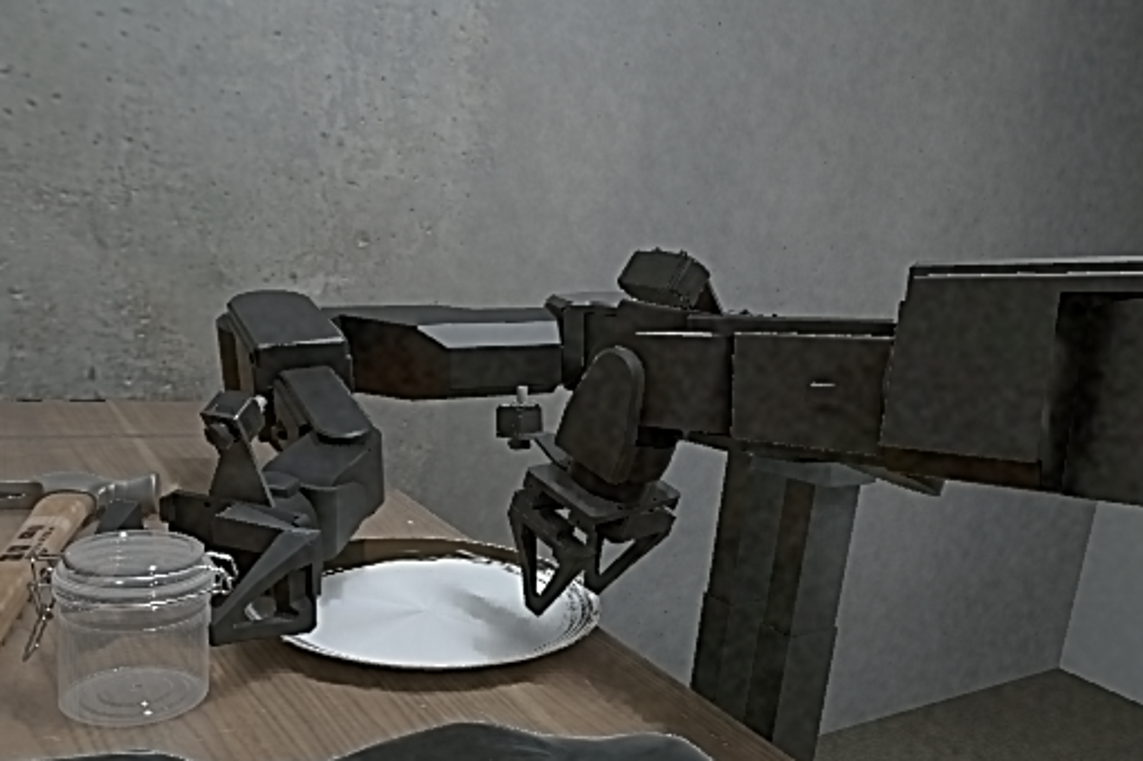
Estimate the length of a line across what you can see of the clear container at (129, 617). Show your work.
Actual size: about 11.2 cm
Edges: (123, 726), (135, 530)
Apparent size = sqrt((135 - 123)^2 + (726 - 530)^2) = 196 px
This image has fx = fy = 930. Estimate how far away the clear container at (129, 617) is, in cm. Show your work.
Depth = focal length * actual size / apparent size = 930 * 11.2 / 196 = 53.1 cm
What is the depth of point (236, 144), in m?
1.31
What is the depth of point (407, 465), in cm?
158.3
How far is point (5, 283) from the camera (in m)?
1.20
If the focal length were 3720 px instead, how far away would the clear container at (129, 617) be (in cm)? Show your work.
Depth = focal length * actual size / apparent size = 3720 * 11.2 / 196 = 212.6 cm
